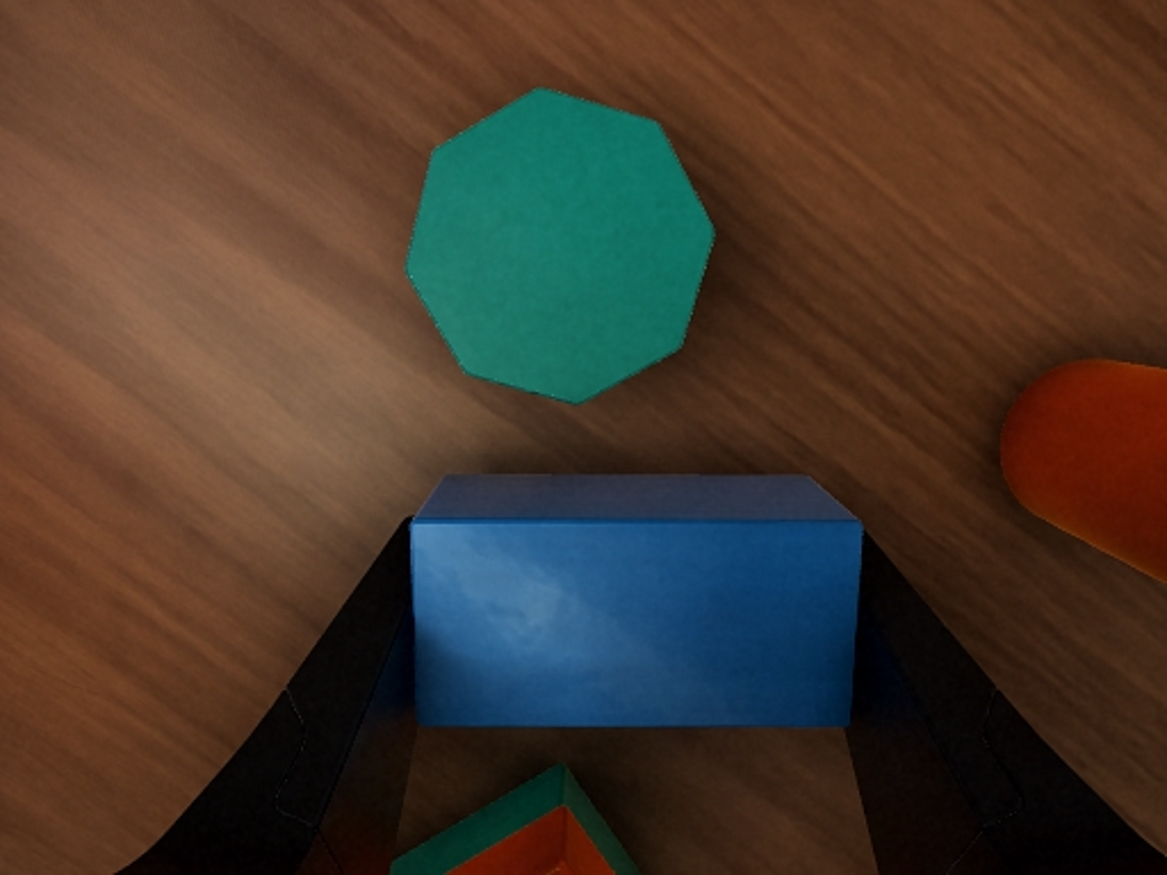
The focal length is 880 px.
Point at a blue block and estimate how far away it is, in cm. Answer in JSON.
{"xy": [712, 561], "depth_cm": 11.6}
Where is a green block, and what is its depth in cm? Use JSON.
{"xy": [564, 222], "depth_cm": 10.5}
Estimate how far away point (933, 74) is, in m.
0.141
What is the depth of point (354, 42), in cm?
14.0
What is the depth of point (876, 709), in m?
0.116
